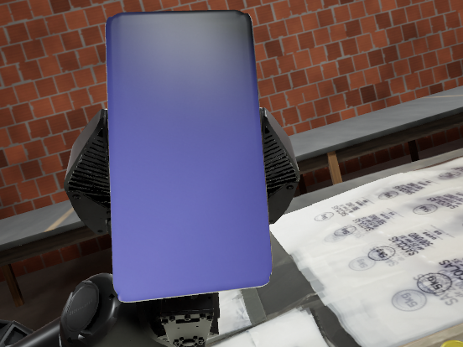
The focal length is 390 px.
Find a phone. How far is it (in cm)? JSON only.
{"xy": [163, 190], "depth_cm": 19.1}
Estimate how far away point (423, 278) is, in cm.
85.3
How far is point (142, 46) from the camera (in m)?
0.21
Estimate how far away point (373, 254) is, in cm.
101.6
